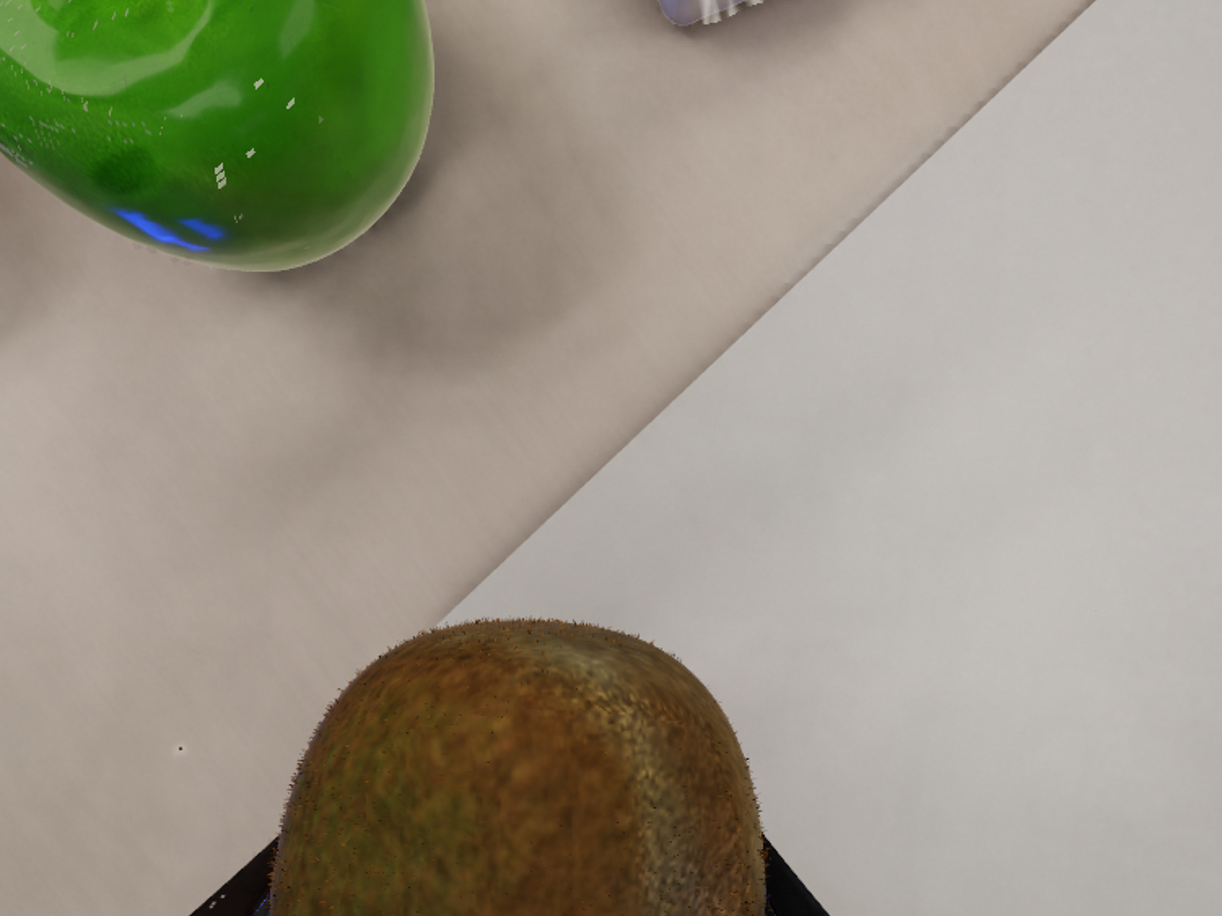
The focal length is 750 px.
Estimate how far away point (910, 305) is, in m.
0.173
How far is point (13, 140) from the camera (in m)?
0.117
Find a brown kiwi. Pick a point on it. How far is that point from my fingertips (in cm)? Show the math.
Where the fingertips would meet: at (532, 861), depth ≈ 10.3 cm
Brown kiwi: at (586, 892), depth ≈ 6.7 cm
Ahead = object depth − fingertip depth = 6.7 − 10.3 = -3.6 cm
Right of the fingertips ≈ 0.9 cm
Down from the fingertips ≈ -1.4 cm
Total distance = √(ahead² + right² + down²) = √((-3.6)² + 0.9² + (-1.4)²) = 4.0 cm
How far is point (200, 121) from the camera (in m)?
0.111
